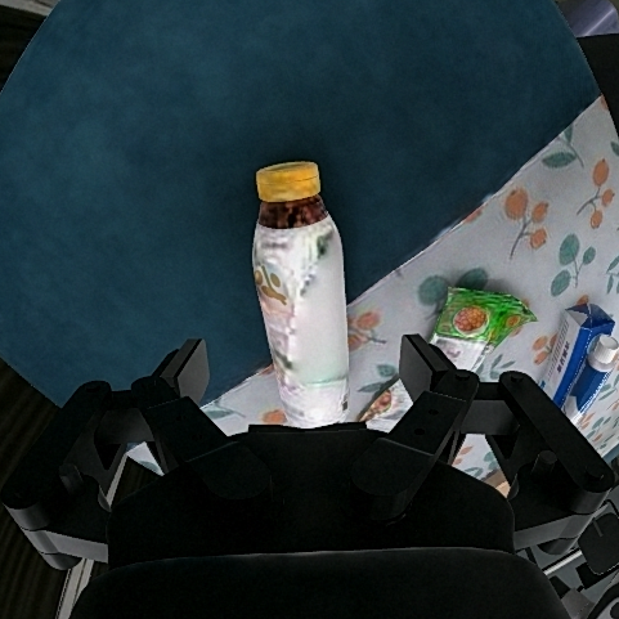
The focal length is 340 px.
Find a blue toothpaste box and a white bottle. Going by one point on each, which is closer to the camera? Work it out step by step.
Blue toothpaste box: pixel (578, 333), depth ~ 27.8 cm
White bottle: pixel (308, 336), depth ~ 22.4 cm
Comparison: 22.4 < 27.8
Closer to the camera: white bottle
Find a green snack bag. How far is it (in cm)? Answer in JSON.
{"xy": [493, 313], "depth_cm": 27.7}
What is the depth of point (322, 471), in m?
0.06
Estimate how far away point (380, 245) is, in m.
0.27
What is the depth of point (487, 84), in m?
0.22
